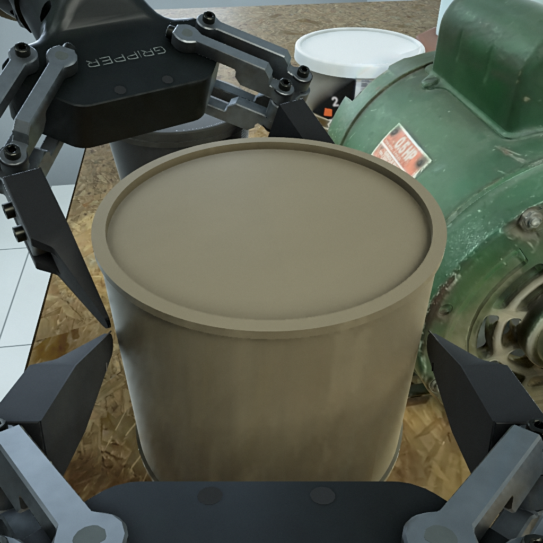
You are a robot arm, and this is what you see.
[INFO] pixel (128, 364) camera depth: 0.178 m
[INFO] front-most of the grey-beige container seen at (284, 320), pixel (293, 447): the grey-beige container seen at (284, 320)
[INFO] pixel (174, 46) depth value: 0.241 m
[INFO] distance from camera to pixel (329, 118): 0.574 m
